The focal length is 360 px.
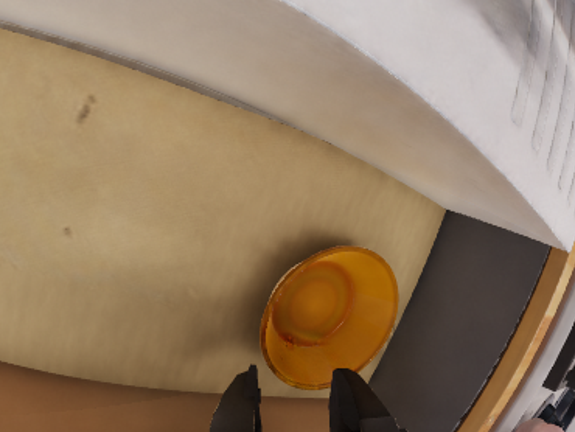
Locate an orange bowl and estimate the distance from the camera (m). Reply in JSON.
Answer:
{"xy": [327, 336], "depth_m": 0.196}

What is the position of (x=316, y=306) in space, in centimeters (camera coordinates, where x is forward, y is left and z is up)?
(18.8, -1.6, -4.9)

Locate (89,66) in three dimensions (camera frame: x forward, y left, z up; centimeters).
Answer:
(12.0, 7.9, 6.2)

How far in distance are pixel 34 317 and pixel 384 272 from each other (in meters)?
0.17

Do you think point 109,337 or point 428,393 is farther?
point 428,393

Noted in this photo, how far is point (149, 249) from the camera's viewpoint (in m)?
0.14

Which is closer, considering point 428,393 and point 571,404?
point 428,393

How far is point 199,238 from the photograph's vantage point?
15.4 cm

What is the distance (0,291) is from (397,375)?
230mm

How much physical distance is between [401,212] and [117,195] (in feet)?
0.51

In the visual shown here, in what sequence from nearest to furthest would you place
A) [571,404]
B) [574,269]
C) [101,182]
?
1. [101,182]
2. [574,269]
3. [571,404]

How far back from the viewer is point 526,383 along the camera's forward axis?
0.508ft

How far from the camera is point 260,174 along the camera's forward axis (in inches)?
6.36

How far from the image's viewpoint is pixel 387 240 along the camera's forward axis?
0.20 meters

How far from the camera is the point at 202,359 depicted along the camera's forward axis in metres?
0.17

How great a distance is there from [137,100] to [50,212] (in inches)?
2.28

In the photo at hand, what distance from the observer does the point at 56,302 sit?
127 mm

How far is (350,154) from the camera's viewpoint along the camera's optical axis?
18.1cm
